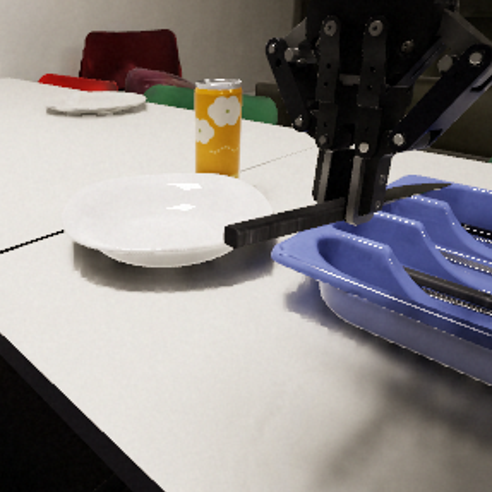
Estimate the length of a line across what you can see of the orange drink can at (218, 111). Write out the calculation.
Real size: about 11.9 cm
Edge pixels: (218, 78), (218, 174)
Size in pixels = 174 - 78 = 96 px
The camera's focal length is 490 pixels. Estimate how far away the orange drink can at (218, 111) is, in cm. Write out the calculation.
Depth = focal length * real size / size in pixels = 490 * 11.9 / 96 = 60.7 cm
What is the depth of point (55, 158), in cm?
81.5
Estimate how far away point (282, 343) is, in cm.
35.2
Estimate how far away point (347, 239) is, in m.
0.409
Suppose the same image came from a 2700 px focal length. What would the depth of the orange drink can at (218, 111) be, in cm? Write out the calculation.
Depth = focal length * real size / size in pixels = 2700 * 11.9 / 96 = 334.7 cm
